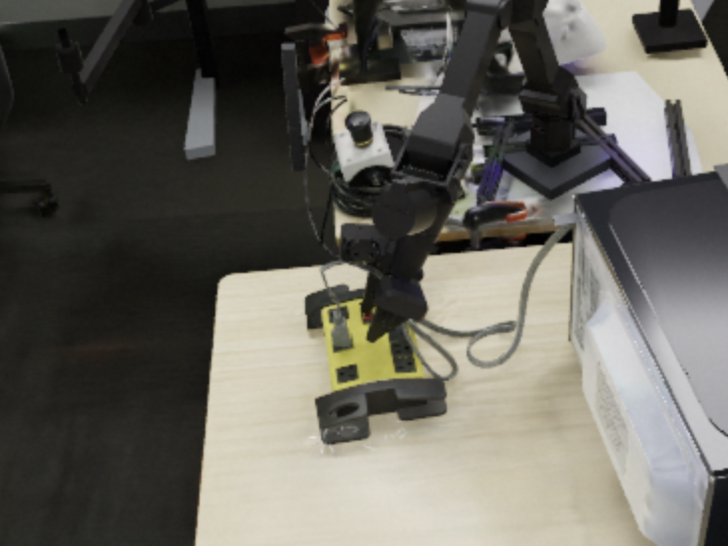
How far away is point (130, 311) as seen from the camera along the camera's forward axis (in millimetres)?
2888

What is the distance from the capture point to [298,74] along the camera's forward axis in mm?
2211

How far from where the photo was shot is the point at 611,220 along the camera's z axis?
4.250ft

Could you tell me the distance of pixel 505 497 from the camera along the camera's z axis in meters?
1.336

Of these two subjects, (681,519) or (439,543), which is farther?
(439,543)

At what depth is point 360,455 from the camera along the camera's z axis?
1.405 meters

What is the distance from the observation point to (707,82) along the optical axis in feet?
6.508

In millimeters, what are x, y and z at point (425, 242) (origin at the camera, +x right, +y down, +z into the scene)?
(75, -38, 1411)

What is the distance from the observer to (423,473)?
1.375 metres

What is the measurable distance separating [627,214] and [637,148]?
1.866ft

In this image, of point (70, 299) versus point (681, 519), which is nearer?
point (681, 519)

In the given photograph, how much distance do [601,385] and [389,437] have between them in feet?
0.991

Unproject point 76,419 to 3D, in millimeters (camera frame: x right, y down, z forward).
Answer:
(-650, 332, 2624)

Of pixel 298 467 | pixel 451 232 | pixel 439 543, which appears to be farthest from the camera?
pixel 451 232

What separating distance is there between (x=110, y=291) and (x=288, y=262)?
0.456 m

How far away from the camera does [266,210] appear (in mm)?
3155

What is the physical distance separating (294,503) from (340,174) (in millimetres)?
632
